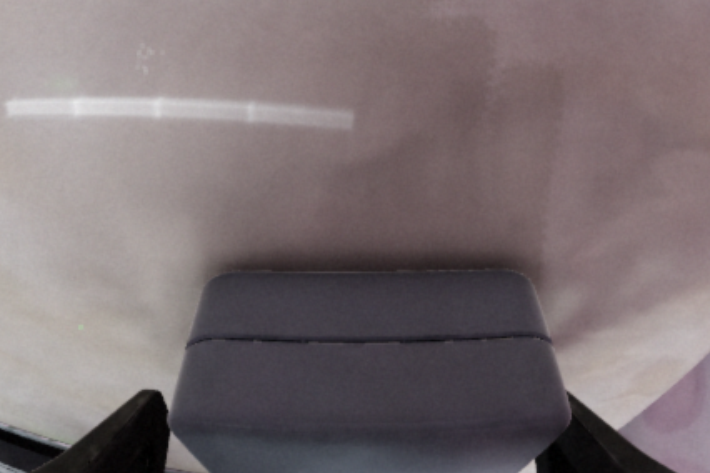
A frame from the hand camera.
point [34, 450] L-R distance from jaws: left 183 mm
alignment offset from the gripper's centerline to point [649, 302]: right 75 mm and up 27 mm
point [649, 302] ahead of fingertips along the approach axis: 8 mm
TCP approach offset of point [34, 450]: 44 mm
